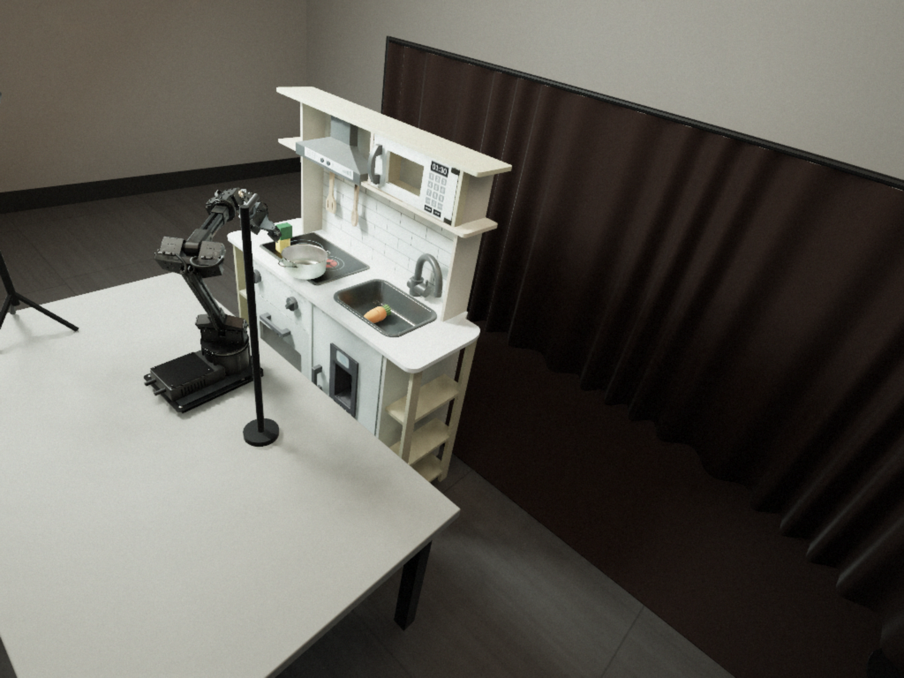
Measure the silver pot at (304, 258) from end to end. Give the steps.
Physical span ≈ 12.0 cm
Endpoints: (281, 255), (325, 267)
Apparent span = √((325 - 281)² + (267 - 255)²) = 46 px
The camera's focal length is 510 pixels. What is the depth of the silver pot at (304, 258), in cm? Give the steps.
Depth = focal length × physical span / apparent span = 510 × 12.0 / 46 = 133.0 cm
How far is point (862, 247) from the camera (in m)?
1.300
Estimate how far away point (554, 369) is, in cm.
212.6
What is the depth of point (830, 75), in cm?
165.1
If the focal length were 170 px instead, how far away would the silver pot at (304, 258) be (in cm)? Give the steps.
Depth = focal length × physical span / apparent span = 170 × 12.0 / 46 = 44.3 cm
